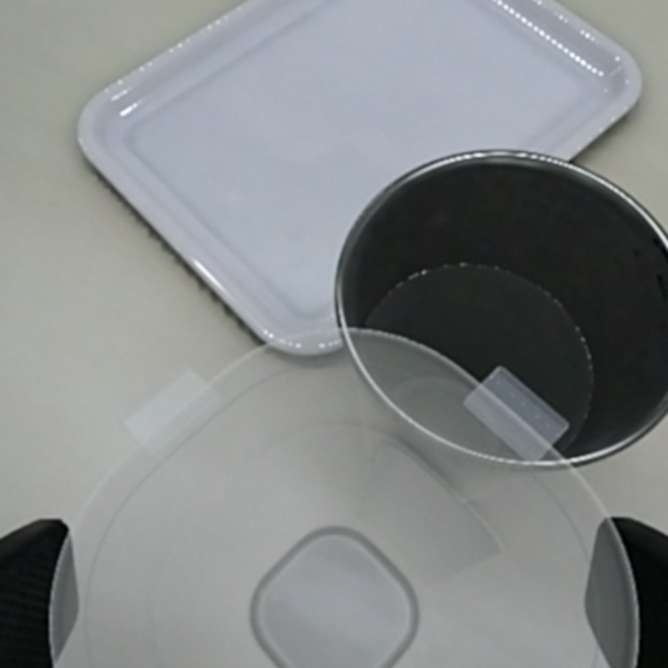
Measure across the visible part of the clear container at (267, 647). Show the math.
Physical size ~ 8.2 cm
Edge pixels: (51, 600), (638, 619)
Apparent size = sqrt((638 - 51)**2 + (619 - 600)**2) = 587 px
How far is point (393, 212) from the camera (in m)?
0.166
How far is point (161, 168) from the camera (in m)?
0.315
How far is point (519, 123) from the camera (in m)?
0.326
